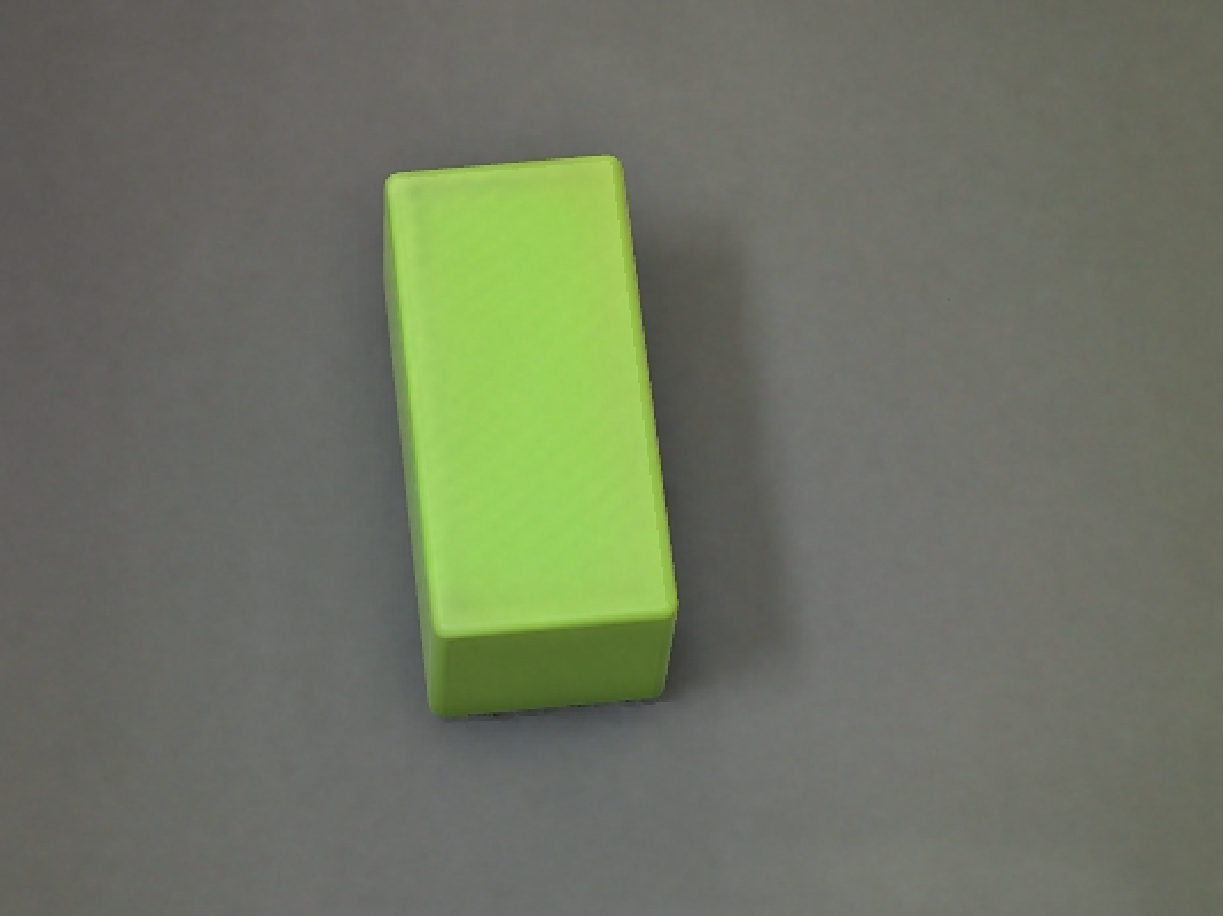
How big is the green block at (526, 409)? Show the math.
Real size ≈ 6.8 cm
Edge pixels: (501, 165), (558, 706)
Size in the image = √((558 − 501)² + (706 − 165)²) = 544 px
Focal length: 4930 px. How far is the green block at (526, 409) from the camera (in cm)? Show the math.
Distance from the camera = focal length × real size ÷ size in the image = 4930 × 6.8 ÷ 544 = 61.6 cm
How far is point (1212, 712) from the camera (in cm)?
62.5
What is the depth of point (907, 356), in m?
0.642
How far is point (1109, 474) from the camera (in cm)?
63.7
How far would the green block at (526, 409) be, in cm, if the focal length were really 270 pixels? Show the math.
Distance from the camera = focal length × real size ÷ size in the image = 270 × 6.8 ÷ 544 = 3.4 cm
